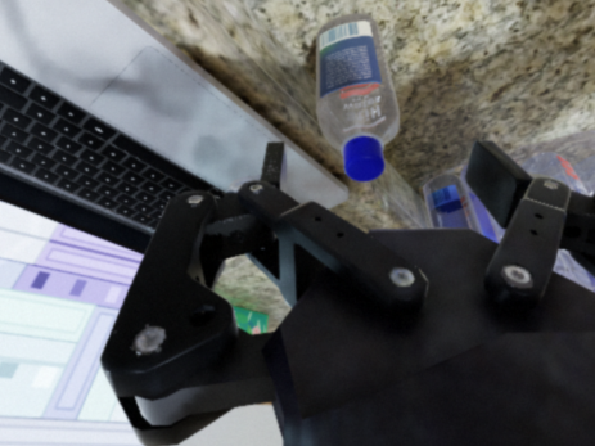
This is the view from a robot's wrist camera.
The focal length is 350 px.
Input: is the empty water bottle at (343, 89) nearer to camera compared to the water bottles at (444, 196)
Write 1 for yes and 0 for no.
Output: 1
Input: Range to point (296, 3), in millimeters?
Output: About 303 mm.
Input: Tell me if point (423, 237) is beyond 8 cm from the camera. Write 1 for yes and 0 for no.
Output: 1
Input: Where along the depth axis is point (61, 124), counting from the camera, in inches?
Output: About 10.9 in.
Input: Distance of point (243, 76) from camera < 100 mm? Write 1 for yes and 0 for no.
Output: 0
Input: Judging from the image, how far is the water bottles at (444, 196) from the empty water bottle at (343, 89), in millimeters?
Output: About 307 mm.
